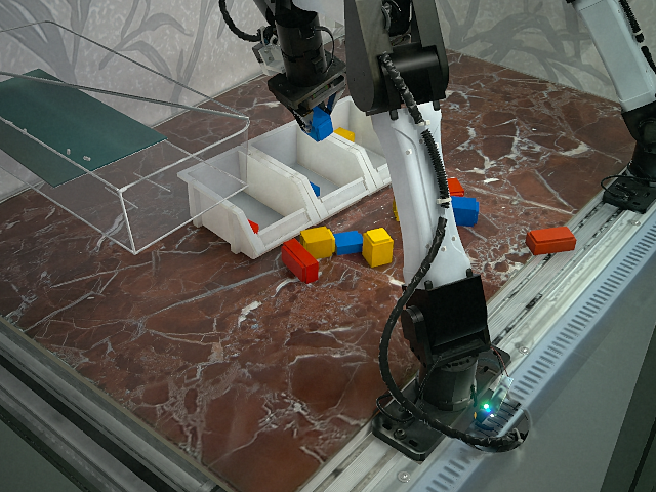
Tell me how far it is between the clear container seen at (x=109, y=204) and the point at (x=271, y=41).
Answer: approx. 62.9 cm
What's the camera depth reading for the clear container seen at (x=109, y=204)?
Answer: approx. 61.2 cm
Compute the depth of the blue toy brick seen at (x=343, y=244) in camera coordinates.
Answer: approx. 117.8 cm
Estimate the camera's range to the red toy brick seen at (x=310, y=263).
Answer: approx. 111.6 cm
